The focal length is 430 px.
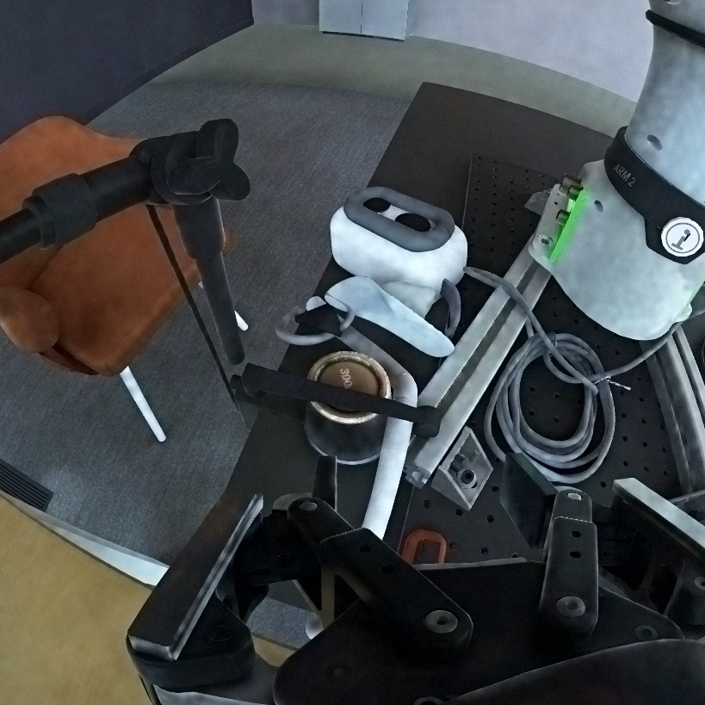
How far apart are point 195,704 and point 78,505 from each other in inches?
52.63

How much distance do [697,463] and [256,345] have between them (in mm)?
1287

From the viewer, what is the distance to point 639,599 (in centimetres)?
9.1

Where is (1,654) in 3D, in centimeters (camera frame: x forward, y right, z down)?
(27.4, -39.0, 32.5)

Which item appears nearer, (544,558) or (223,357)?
(544,558)

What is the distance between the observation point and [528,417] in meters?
0.348

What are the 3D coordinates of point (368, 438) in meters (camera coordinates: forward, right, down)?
(0.294, 0.011, 0.060)

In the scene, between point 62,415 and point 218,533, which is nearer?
point 218,533

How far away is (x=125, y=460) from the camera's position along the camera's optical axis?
115.1cm

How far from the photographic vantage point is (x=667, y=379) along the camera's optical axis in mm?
360

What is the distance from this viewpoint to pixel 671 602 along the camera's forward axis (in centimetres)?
7.0

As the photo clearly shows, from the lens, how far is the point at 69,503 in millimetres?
1057

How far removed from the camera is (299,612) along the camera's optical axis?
94.9 centimetres

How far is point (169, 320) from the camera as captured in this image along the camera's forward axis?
1.455m

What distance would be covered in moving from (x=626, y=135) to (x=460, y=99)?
64.1 cm

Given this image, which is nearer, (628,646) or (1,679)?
(628,646)

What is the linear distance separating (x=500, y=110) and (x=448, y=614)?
3.109 ft
